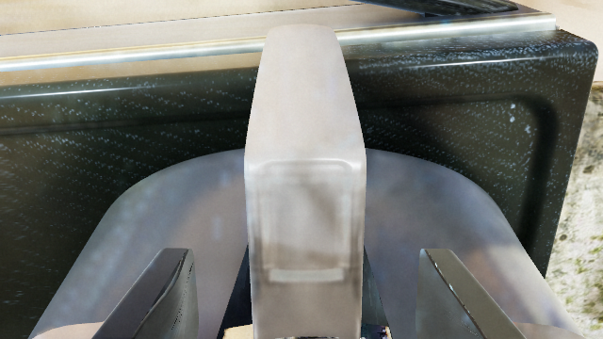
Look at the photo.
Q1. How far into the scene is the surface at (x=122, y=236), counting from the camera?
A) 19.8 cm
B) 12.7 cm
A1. A)

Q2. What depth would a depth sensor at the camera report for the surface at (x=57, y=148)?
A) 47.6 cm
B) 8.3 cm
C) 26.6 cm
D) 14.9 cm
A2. C)

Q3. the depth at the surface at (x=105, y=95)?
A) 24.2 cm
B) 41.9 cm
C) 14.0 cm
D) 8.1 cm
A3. A)

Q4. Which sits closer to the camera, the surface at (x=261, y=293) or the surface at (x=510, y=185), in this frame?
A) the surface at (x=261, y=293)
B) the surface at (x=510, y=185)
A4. A)

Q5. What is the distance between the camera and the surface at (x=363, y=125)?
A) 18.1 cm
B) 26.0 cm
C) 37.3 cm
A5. B)

